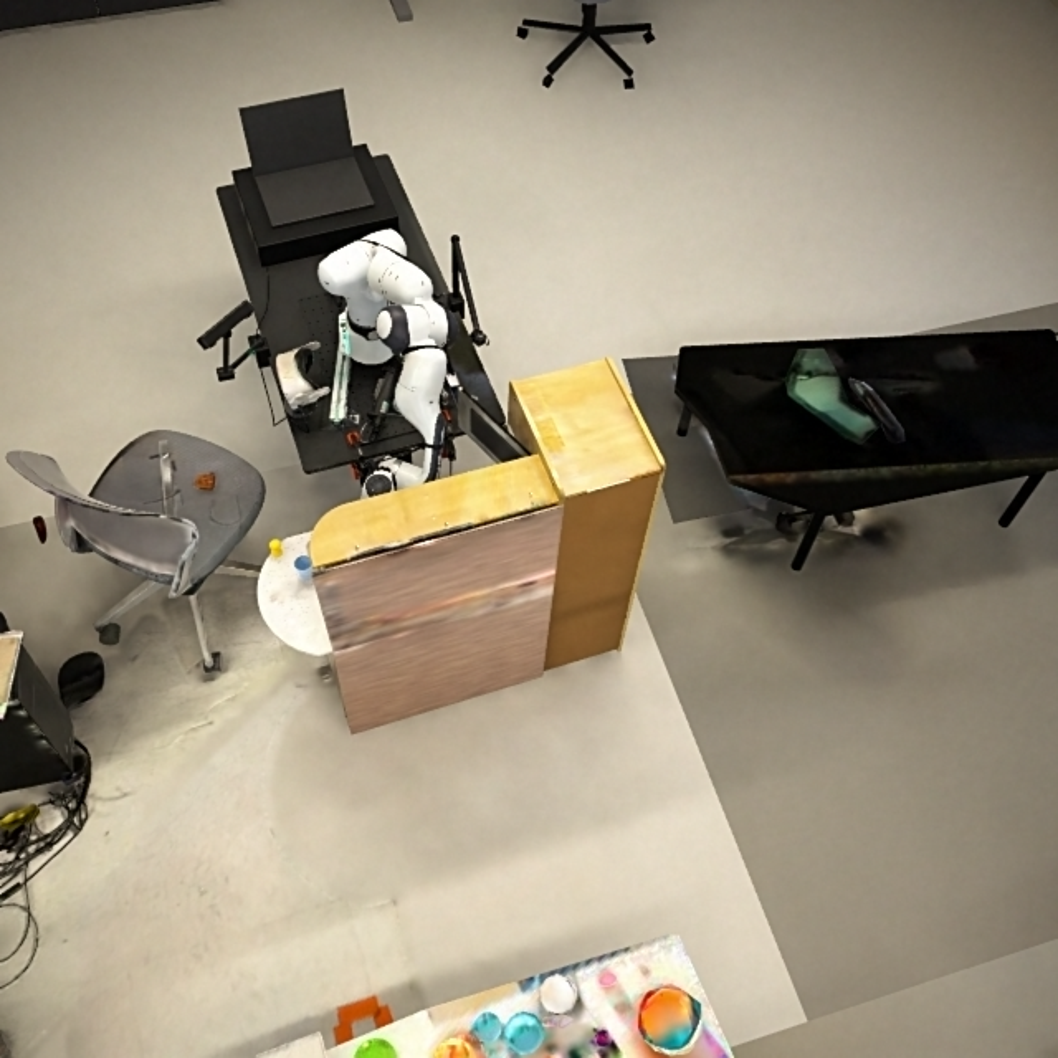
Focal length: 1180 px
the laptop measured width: 0.33 metres
